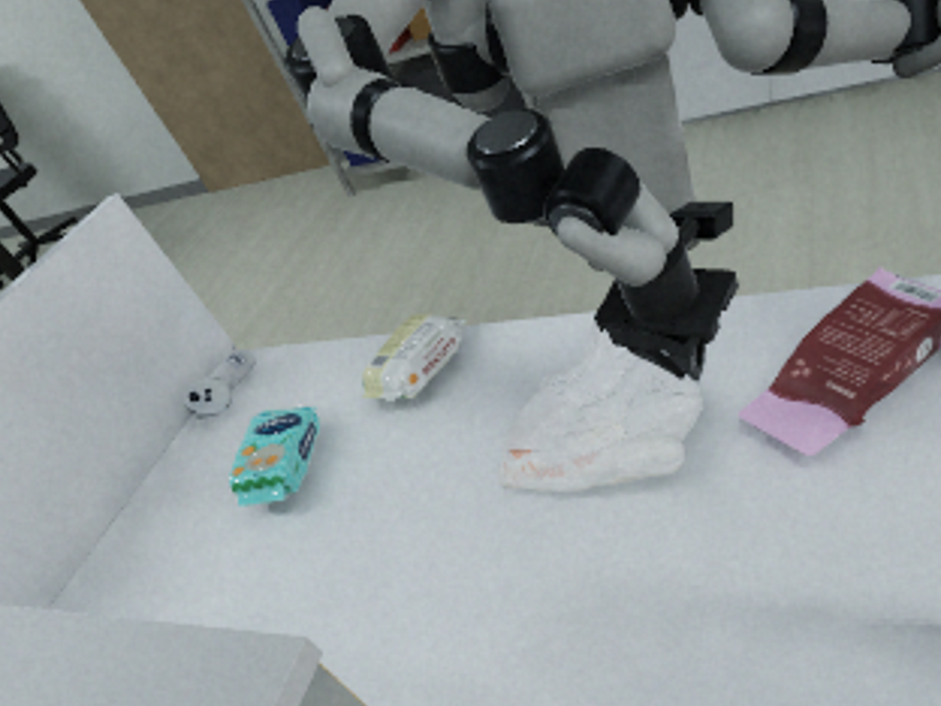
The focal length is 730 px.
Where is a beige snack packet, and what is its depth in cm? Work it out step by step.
Pixel: (411, 357)
Opposite edges: (374, 398), (447, 317)
Span in pixels = sqrt((447 - 374)^2 + (398 - 317)^2) = 109 px
Actual span ≈ 14.2 cm
Depth = focal length * actual span / span in pixels = 730 * 14.2 / 109 = 95.1 cm
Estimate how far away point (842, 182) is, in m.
2.25
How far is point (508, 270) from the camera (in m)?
2.55
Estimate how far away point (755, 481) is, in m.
0.68
